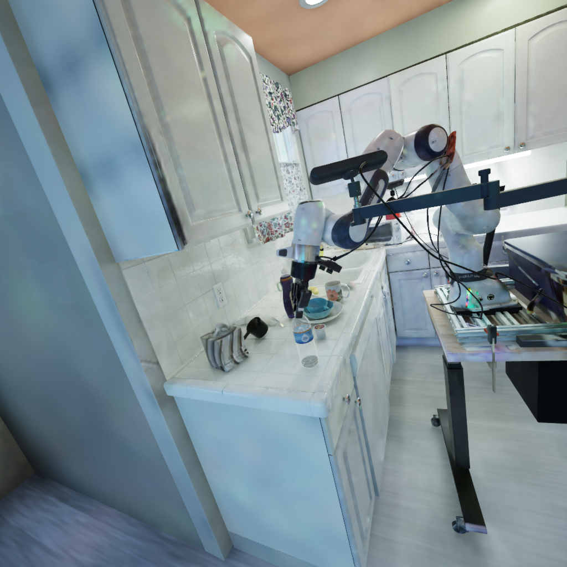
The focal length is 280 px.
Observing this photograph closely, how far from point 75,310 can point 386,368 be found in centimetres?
170.3

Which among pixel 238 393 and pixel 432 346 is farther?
pixel 432 346

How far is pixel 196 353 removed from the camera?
121.3 cm

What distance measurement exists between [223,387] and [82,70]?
3.157 feet

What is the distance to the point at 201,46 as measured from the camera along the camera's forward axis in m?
0.916

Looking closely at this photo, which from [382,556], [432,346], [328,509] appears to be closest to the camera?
[328,509]

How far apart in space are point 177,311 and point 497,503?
1614 mm

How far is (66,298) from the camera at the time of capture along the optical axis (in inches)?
40.77

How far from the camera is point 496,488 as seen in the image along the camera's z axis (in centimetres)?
129.0

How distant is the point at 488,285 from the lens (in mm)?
1039

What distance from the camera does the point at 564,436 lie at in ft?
4.731

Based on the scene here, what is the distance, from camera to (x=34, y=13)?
2.332ft

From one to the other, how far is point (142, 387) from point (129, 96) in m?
0.922

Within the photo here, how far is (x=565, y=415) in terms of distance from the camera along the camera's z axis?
0.998m

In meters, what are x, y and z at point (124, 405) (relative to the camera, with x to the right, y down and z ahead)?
(-0.644, 0.495, 1.143)

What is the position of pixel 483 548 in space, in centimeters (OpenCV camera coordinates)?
(78.4, 104.0, 110.6)

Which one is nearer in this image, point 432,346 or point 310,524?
point 310,524
